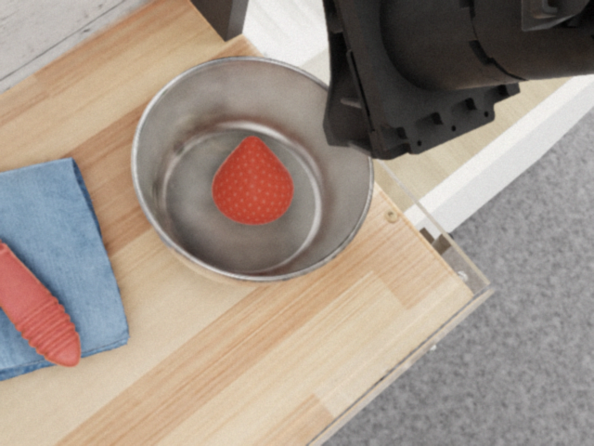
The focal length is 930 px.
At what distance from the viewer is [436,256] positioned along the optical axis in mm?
523

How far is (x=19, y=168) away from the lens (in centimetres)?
49.3

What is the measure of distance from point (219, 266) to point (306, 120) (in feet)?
0.300

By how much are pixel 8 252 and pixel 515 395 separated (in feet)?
2.655

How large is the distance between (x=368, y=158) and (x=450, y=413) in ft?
2.343

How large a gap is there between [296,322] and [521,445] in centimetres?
70.6

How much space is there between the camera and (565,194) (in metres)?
1.238

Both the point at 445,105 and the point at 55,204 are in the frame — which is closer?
the point at 445,105

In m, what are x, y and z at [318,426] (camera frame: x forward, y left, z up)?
(0.481, -0.011, -0.104)

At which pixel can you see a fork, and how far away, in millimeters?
(58,337), 454 millimeters

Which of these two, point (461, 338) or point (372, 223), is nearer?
point (372, 223)

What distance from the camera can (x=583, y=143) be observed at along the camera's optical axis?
1268 mm

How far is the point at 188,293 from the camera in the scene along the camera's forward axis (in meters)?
0.492

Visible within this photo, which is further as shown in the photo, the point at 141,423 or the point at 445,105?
the point at 141,423

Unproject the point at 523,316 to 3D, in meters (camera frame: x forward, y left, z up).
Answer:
(1.170, -0.284, -0.117)

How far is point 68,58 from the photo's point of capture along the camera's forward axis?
0.525 metres

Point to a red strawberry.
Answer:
[249,201]

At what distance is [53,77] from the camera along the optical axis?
0.520 metres

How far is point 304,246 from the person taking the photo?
49.3cm
